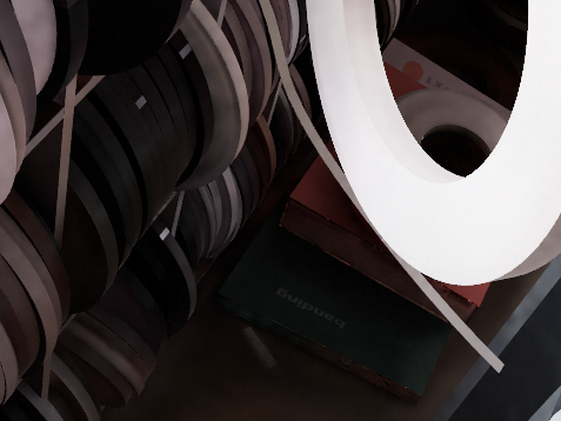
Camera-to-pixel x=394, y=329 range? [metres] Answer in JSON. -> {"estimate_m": 2.30}
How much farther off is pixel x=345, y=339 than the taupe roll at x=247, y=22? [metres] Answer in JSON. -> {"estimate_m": 0.76}
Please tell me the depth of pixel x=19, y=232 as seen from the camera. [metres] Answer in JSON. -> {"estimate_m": 1.24}
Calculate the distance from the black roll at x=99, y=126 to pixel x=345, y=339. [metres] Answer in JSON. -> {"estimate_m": 1.08}
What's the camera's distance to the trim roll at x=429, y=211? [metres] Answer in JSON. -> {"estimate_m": 0.78}
